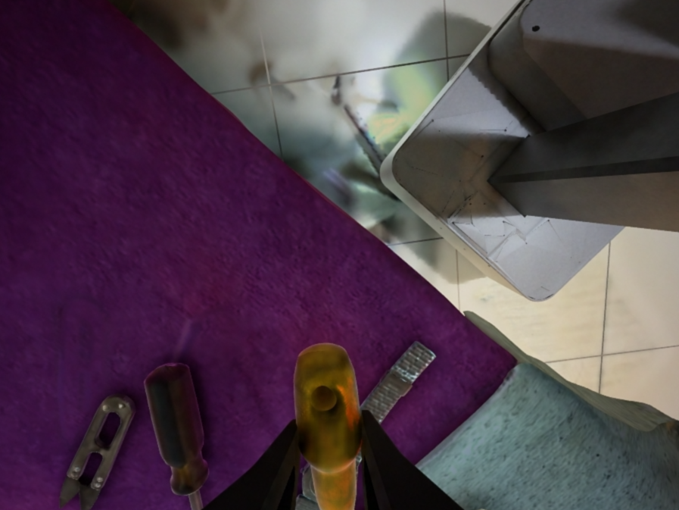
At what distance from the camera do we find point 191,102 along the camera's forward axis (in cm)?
14.3

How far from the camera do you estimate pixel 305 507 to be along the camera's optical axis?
0.182m

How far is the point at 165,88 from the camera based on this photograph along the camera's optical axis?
142 mm

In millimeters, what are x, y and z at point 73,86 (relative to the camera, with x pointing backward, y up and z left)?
(-141, 77, 122)

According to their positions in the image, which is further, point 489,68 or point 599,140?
point 489,68

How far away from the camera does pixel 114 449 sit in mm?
173

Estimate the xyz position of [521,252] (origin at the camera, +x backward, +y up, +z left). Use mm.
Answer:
(-679, 3, -410)

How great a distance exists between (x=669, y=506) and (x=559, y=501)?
0.077 meters

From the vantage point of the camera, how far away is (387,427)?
17.8 centimetres

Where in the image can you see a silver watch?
[378, 398]

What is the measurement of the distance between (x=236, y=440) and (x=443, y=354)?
5.34 inches

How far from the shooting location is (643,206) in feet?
1.201

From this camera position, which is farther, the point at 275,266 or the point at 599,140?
the point at 599,140

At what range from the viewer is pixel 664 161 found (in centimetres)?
30.2

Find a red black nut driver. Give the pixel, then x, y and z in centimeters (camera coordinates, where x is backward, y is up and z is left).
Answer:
(184, 416), at (-15.4, -8.5, 8.2)

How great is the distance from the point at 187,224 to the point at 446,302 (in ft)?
0.472

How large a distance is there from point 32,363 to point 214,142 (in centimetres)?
16.5

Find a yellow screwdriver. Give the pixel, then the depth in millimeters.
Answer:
[329, 430], 96 millimeters

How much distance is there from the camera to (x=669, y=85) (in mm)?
431

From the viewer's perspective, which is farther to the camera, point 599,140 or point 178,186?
point 599,140

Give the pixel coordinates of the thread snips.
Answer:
[71, 489]
